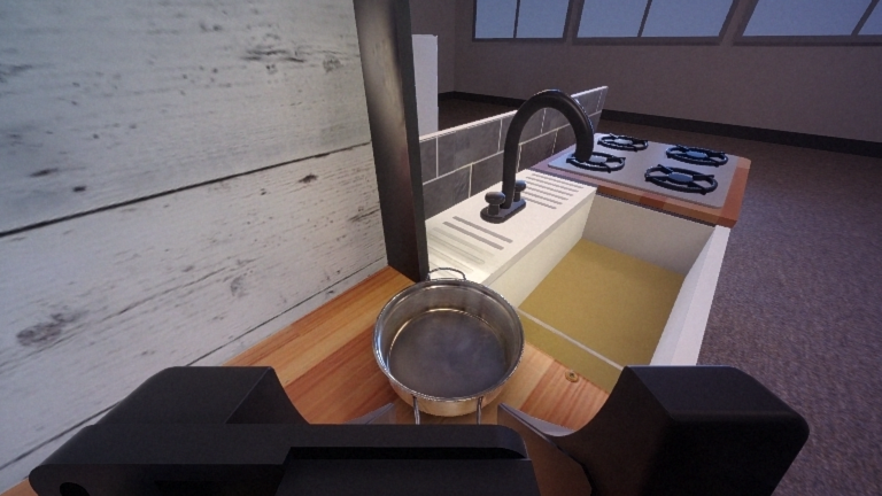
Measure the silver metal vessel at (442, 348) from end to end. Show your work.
True size ≈ 9.5 cm
Opposite edges: (382, 307), (502, 389)
Size in the image = √((502 − 382)² + (389 − 307)²) = 145 px
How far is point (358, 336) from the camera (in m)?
0.223
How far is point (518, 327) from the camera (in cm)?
19.4
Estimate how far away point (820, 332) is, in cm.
87.5
